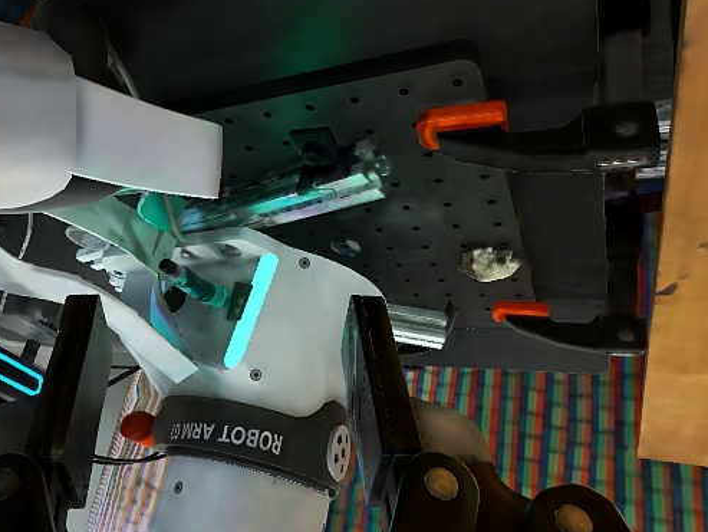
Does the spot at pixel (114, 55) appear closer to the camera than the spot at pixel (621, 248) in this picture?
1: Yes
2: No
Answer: 1: Yes
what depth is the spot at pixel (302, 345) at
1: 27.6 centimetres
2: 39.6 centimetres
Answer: 2: 39.6 centimetres
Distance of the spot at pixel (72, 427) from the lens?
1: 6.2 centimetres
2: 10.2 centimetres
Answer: 2: 10.2 centimetres
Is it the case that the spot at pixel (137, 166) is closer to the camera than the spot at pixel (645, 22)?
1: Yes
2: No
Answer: 1: Yes
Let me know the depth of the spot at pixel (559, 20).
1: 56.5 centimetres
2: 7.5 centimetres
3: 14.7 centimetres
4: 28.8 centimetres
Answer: 4: 28.8 centimetres
